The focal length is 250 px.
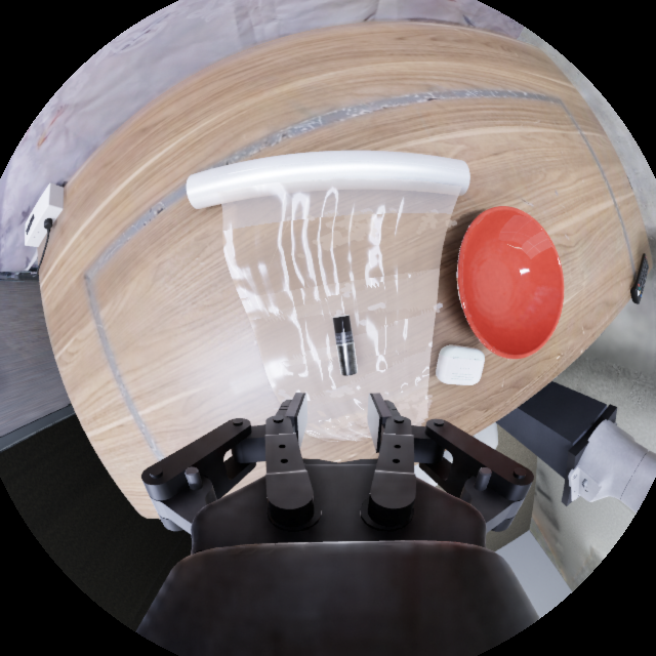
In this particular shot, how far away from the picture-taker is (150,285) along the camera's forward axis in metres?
0.266

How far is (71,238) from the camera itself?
0.259 m

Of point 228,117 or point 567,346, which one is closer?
point 228,117

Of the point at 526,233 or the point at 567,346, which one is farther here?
the point at 567,346

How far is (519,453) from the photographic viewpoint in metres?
1.191

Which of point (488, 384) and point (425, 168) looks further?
point (488, 384)

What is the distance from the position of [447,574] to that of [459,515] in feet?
0.142

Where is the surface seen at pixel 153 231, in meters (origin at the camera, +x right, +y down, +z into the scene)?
(-0.235, -0.130, 0.258)

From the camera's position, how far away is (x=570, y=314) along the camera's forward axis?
0.256 metres

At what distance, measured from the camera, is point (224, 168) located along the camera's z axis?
0.681 ft

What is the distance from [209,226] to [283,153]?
12.6cm

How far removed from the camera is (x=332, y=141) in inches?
9.56

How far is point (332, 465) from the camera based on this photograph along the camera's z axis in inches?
3.05

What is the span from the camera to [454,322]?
0.862 ft

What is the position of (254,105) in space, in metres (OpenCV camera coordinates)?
(-0.102, -0.311, 0.236)

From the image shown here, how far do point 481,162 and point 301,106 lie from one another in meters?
0.253

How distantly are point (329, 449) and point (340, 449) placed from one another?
1.4cm
